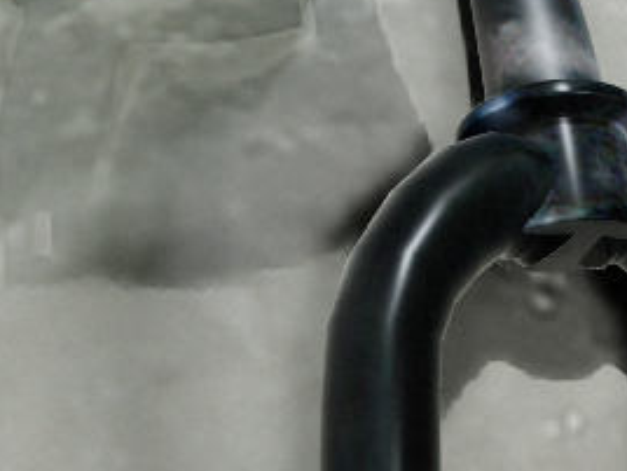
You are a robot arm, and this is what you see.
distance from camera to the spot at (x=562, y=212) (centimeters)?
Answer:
About 10.1 cm.
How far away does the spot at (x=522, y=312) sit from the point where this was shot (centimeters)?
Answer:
About 13.5 cm.
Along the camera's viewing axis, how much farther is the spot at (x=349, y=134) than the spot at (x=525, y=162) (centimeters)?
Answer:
About 4.4 cm.
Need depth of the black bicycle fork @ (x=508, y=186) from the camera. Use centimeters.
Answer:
About 10.1 cm.
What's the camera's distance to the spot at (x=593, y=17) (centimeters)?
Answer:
About 17.6 cm.
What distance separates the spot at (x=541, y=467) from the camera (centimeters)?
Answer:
About 12.1 cm.
